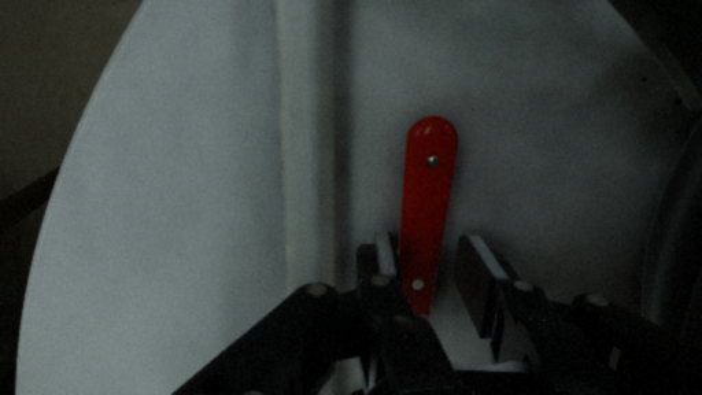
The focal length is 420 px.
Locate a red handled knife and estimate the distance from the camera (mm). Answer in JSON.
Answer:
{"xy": [427, 169], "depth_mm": 153}

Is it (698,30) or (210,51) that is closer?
(698,30)

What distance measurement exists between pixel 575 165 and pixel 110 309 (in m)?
0.207

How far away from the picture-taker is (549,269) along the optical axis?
0.177 m

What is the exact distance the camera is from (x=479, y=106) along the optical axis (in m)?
0.156

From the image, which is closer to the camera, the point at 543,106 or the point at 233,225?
the point at 543,106

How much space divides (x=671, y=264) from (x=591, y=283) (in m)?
0.046

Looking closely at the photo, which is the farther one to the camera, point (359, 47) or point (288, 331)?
point (359, 47)

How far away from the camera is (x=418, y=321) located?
0.315 ft

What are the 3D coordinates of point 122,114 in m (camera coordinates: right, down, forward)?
(-0.088, -0.032, 0.161)

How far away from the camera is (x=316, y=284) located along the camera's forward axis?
0.381 ft

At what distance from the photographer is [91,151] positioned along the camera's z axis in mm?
166

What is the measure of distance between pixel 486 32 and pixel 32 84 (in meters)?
1.037

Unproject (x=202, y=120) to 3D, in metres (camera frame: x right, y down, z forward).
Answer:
(-0.058, -0.030, 0.162)

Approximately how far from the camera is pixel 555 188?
0.544ft

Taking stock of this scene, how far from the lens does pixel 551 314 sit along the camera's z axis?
0.109m

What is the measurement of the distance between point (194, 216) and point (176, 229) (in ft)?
0.034

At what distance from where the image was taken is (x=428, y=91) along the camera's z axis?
0.505ft
